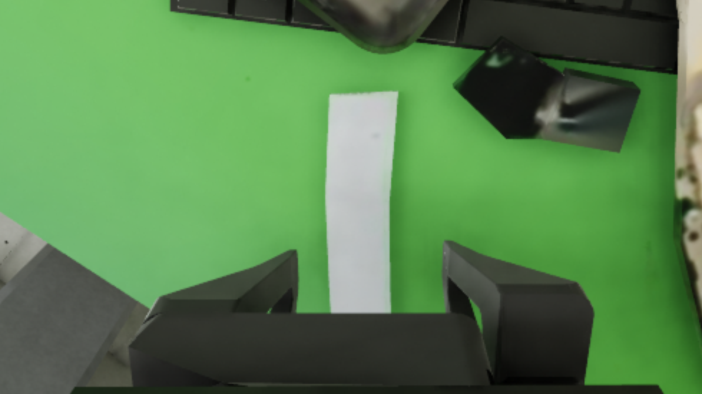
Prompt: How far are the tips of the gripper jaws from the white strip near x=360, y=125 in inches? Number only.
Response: 1.8

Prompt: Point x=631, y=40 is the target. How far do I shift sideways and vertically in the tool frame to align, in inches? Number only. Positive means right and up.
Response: [3.2, 2.9]

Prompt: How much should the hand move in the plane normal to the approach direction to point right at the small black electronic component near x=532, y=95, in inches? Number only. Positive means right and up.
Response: [2.0, 2.2]

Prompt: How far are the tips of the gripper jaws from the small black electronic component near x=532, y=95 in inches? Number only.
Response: 3.0

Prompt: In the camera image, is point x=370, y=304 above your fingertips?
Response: no

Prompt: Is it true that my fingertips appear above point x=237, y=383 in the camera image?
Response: yes

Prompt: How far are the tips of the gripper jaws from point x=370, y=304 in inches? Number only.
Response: 1.0

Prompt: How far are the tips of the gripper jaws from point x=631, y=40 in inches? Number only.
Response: 4.3

